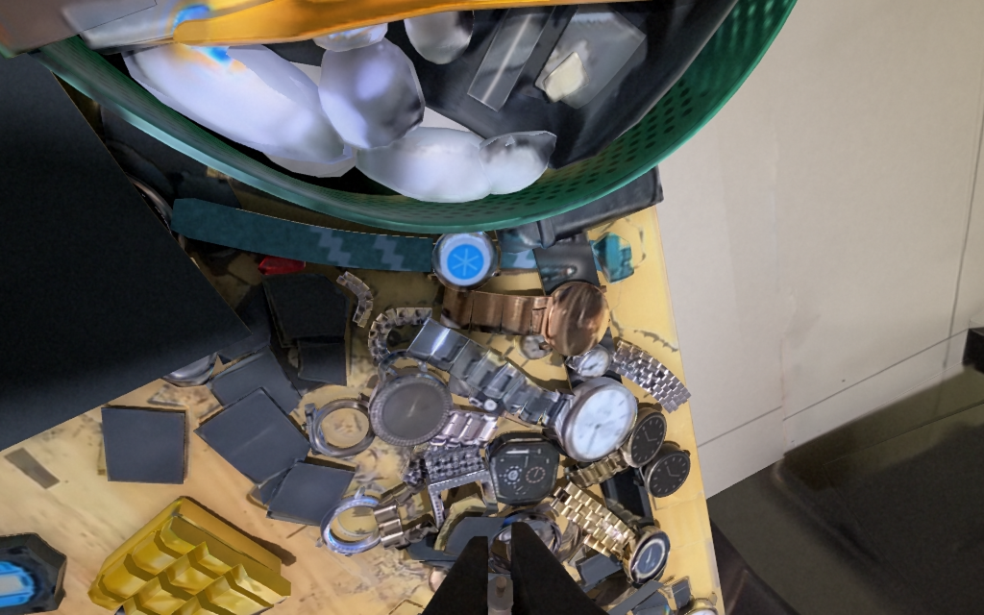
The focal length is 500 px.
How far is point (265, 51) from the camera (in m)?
0.135
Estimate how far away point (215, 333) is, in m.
0.203
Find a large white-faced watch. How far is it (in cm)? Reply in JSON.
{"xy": [608, 405], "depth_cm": 26.5}
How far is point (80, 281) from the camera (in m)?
0.183
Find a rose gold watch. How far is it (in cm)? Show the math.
Pixel: (584, 323)
Edge pixels: (444, 298), (611, 324)
Size in pixels = sqrt((611 - 444)^2 + (324 - 298)^2) = 169 px
Real size: about 8.4 cm
Distance = focal length * real size / size in pixels = 500 * 8.4 / 169 = 24.9 cm
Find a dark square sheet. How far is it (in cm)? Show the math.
Pixel: (294, 493)
Edge pixels: (275, 488), (340, 499)
Size in pixels = sqrt((340 - 275)^2 + (499 - 488)^2) = 66 px
Real size: about 3.4 cm
Distance = focal length * real size / size in pixels = 500 * 3.4 / 66 = 25.8 cm
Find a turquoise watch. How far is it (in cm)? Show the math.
Pixel: (272, 236)
Edge pixels: (171, 229), (496, 266)
Size in pixels = sqrt((496 - 171)^2 + (266 - 229)^2) = 327 px
Real size: about 13.1 cm
Distance = focal length * real size / size in pixels = 500 * 13.1 / 327 = 20.0 cm
